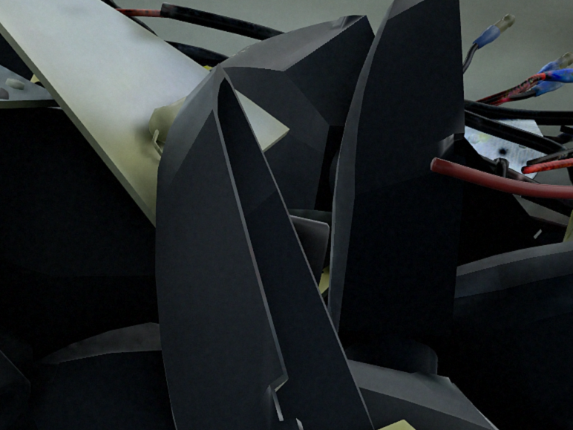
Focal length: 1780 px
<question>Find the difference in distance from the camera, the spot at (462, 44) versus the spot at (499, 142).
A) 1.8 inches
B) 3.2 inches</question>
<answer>B</answer>
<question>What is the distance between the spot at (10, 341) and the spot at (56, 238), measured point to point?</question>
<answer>0.6 inches</answer>
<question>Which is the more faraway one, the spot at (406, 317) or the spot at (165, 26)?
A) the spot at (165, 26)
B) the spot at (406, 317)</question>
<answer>A</answer>
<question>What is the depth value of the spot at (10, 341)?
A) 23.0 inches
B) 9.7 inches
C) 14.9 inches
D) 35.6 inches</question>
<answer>B</answer>
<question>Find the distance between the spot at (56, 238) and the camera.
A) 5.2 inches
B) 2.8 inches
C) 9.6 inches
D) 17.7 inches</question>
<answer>C</answer>
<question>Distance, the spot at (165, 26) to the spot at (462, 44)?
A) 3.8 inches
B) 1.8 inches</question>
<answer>A</answer>
